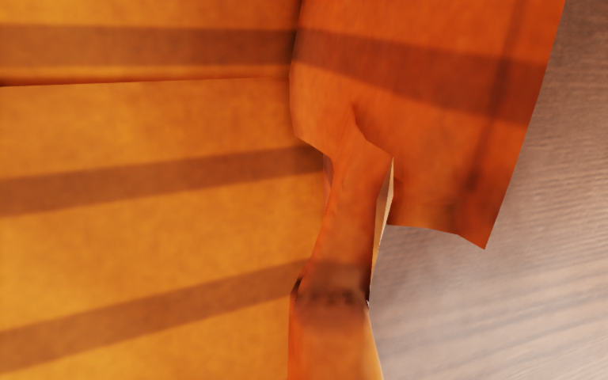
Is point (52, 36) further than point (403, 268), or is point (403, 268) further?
point (403, 268)

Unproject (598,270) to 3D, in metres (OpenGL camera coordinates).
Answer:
(0.115, -0.031, -0.267)

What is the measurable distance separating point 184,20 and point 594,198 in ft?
0.583

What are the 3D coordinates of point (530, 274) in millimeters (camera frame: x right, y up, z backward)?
(79, -30, -240)

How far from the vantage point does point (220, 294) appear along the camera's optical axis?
14.2 centimetres

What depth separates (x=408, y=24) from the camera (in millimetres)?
105

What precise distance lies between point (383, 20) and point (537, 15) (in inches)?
1.44

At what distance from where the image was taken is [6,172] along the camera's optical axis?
11.5 centimetres

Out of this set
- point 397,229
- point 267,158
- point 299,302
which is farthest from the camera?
point 397,229

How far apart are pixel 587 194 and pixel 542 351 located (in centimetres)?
6.2

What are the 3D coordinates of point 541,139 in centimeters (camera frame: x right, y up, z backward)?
(7.7, 1.6, -22.2)

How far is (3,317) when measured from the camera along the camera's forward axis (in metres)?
0.116

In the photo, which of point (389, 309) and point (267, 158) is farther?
point (389, 309)

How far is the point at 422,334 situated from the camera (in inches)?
8.45

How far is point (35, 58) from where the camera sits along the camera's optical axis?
0.392ft

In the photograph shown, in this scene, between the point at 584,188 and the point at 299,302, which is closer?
the point at 299,302

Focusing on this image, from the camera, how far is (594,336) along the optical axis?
28.0 centimetres

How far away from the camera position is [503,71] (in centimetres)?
8.3

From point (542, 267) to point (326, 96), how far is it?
14.5cm

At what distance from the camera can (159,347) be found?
13.4 centimetres

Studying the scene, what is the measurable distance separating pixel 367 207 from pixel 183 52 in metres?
0.064

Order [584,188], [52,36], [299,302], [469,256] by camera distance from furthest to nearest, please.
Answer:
[584,188]
[469,256]
[52,36]
[299,302]

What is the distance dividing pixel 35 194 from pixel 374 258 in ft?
0.206
